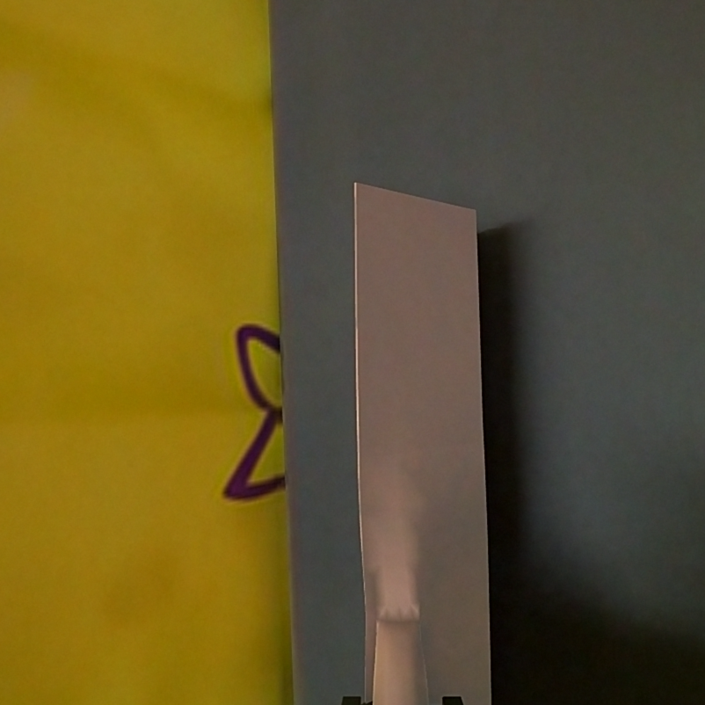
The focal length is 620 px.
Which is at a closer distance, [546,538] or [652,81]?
[652,81]

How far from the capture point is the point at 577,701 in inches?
6.07

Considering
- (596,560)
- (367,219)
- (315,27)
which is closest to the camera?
(367,219)

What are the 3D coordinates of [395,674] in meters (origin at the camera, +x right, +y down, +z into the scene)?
(0.008, 0.054, 0.111)

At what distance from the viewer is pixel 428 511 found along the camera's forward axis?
129 mm

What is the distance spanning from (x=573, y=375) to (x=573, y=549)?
0.04 meters

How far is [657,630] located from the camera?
0.452 ft

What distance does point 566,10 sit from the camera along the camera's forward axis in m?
0.15

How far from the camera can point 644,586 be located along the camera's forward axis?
140 millimetres

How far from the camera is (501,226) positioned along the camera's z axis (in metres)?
0.17

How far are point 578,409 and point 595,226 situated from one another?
45 mm

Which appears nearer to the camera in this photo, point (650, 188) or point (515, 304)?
point (650, 188)

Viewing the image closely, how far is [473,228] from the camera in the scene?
14.4cm

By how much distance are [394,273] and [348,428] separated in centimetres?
10.7

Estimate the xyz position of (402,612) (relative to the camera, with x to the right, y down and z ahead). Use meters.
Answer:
(0.010, 0.048, 0.121)

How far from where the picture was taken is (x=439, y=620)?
128 mm

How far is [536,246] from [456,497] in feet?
0.23

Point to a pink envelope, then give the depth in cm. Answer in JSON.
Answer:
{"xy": [432, 311], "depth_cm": 13.4}
